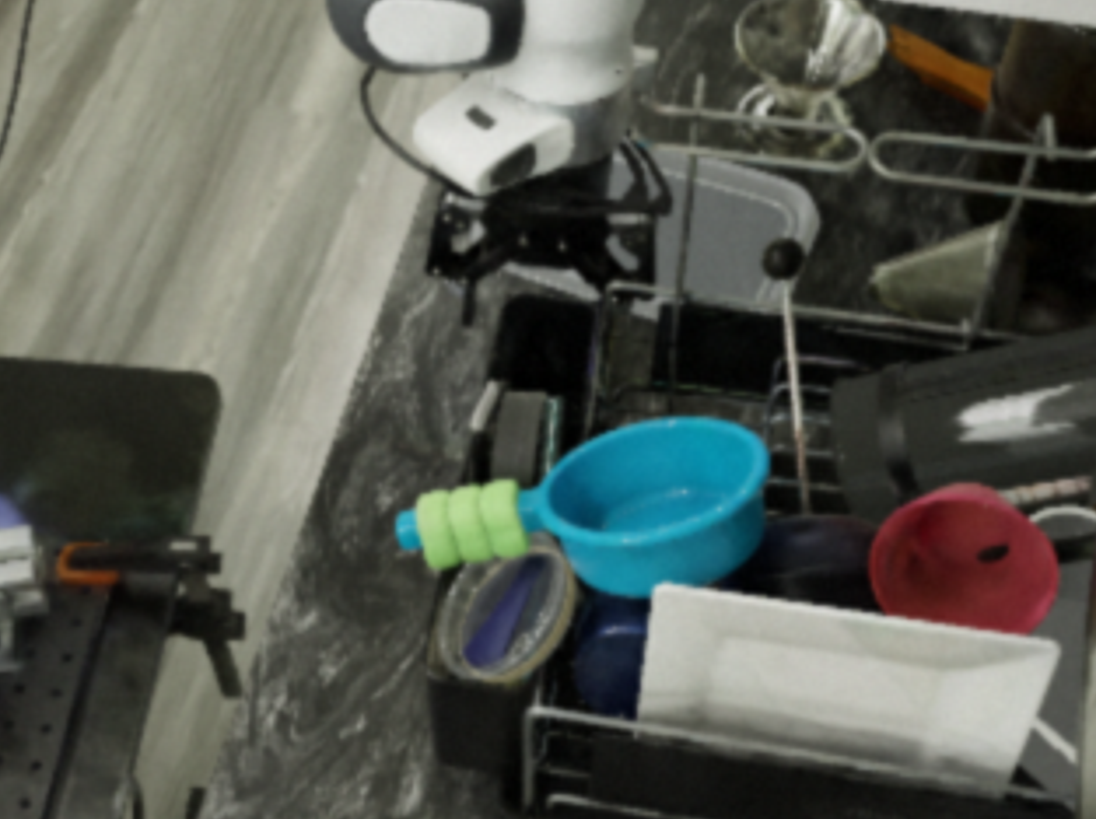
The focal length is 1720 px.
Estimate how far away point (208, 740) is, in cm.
200.1
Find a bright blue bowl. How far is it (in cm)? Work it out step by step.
Pixel: (684, 526)
Endpoints: (423, 554), (762, 486)
Span in the image = √((762 − 423)² + (554 − 486)²) = 346 px
Actual span ≈ 17.5 cm
Distance from the camera = focal length × actual span ÷ span in the image = 1720 × 17.5 ÷ 346 = 87.0 cm
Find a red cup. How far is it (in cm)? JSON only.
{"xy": [975, 596], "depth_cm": 84.9}
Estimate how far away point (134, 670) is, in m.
1.121
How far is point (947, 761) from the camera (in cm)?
85.5
